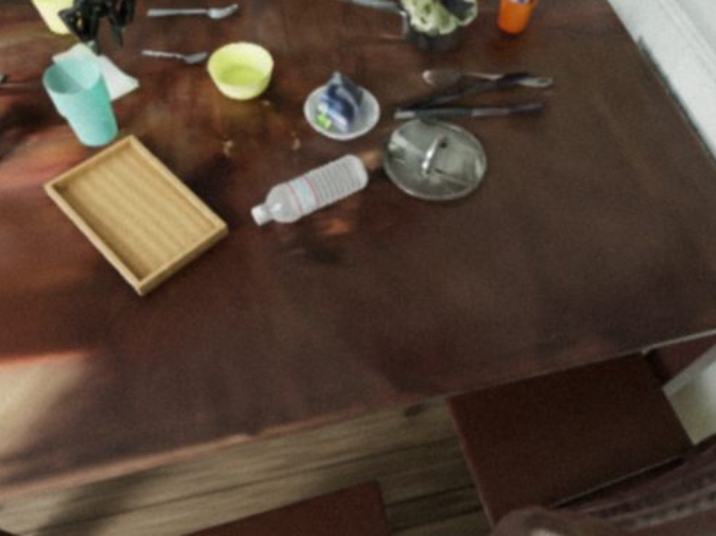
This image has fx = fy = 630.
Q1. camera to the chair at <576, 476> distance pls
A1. 1155 mm from the camera.

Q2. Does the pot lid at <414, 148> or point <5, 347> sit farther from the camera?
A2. The pot lid at <414, 148> is further away.

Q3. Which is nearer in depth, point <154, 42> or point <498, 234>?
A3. Point <498, 234>, it seems.

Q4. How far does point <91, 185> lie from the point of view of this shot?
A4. The camera is 1066 mm from point <91, 185>.

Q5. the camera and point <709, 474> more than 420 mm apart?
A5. yes

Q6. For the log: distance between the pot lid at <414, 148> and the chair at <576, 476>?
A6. Around 659 mm.

